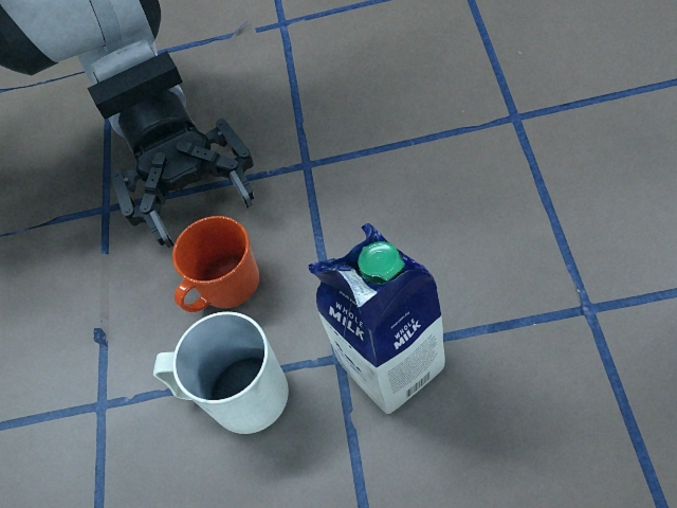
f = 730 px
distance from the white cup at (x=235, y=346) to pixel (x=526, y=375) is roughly 26.9 cm
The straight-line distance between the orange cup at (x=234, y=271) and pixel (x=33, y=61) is 30.7 cm.
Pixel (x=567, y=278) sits 70.4 cm from the camera.
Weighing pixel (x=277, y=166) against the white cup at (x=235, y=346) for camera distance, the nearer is the white cup at (x=235, y=346).
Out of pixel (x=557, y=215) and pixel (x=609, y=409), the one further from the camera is pixel (x=557, y=215).
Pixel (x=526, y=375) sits 66.2 cm from the camera.
